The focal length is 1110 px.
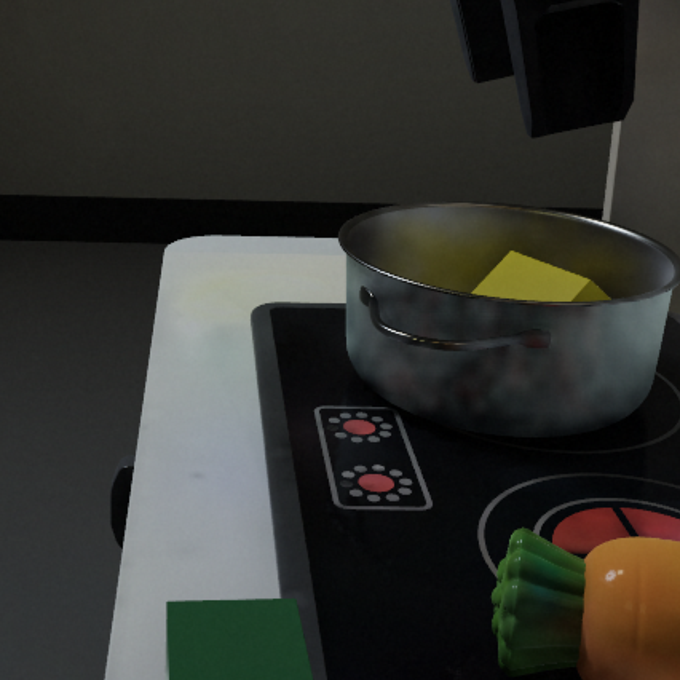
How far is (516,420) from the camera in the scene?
37.0 centimetres

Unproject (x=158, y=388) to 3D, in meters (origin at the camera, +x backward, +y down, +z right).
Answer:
(-0.407, 0.017, -0.067)

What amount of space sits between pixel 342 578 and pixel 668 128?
0.909 ft

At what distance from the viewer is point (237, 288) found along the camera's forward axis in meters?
0.513

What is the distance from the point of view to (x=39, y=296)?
2.047 m

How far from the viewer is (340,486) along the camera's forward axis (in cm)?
34.4

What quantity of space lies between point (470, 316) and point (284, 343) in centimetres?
10.7

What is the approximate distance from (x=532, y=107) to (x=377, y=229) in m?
0.198

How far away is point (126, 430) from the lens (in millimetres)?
1579

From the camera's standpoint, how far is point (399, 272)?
17.92 inches

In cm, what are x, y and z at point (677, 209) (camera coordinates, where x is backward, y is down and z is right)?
(-49.8, -5.9, 14.7)

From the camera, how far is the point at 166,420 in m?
0.384

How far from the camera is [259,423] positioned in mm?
387
